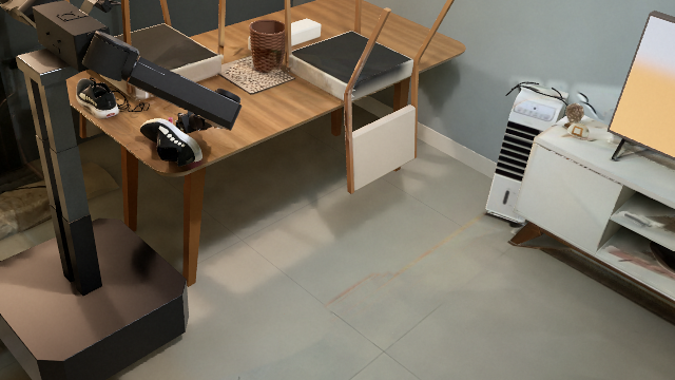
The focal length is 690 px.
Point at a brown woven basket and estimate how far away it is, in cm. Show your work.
Location: (269, 40)
Opposite edges: (266, 19), (266, 72)
Size in the image = 72 - 19 = 53 px
True size ≈ 23.8 cm
Distance = focal length · true size / size in the image = 690 · 23.8 / 53 = 309.8 cm
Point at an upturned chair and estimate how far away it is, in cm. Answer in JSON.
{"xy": [352, 58], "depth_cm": 301.0}
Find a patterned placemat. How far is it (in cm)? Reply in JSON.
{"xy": [240, 71], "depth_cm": 301.6}
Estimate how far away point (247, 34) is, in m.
3.339
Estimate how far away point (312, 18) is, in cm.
356.3
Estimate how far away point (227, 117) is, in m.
2.096
